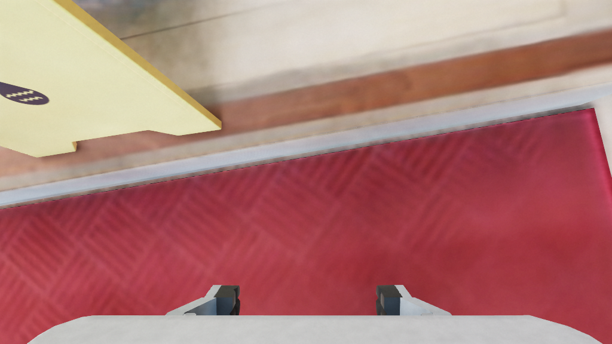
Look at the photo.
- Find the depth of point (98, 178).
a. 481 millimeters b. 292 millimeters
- a
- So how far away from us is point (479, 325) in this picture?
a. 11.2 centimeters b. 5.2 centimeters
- a
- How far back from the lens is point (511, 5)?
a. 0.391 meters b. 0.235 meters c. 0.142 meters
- a
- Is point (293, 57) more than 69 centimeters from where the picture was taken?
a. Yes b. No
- b
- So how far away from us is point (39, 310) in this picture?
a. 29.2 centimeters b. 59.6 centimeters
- b
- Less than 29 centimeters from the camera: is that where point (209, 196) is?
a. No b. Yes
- a
